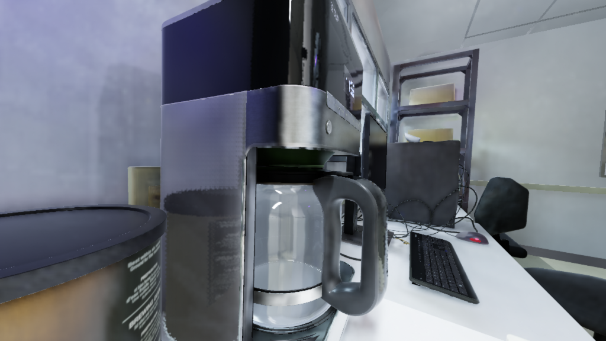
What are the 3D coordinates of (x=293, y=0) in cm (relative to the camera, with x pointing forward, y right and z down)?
(14.3, -0.7, -12.3)

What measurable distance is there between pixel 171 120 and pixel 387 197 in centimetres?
128.2

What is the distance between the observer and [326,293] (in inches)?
8.00

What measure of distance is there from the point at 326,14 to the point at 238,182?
15.1 cm

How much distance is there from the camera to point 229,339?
0.575 feet

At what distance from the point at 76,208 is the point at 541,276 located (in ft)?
5.913

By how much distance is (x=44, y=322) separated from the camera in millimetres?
94

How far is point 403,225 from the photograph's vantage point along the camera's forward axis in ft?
3.698

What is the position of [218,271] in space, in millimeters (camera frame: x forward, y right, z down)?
(180, -77, 92)

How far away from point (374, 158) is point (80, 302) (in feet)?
2.544

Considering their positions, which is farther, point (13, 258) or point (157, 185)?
point (157, 185)

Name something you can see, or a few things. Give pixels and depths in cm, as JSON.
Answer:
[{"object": "black keyboard", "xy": [448, 279], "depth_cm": 57.8}, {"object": "glass coffee pot", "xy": [288, 249], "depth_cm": 18.9}, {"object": "computer mouse", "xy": [478, 237], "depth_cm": 89.6}]

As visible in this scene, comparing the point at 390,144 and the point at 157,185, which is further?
the point at 390,144

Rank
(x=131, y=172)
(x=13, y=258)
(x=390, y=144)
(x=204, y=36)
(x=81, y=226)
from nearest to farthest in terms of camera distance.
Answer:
(x=13, y=258), (x=81, y=226), (x=204, y=36), (x=131, y=172), (x=390, y=144)

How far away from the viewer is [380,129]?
89.5cm

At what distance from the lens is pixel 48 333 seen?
9.5 cm

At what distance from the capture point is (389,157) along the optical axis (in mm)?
1257

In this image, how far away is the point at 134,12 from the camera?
27.6 centimetres
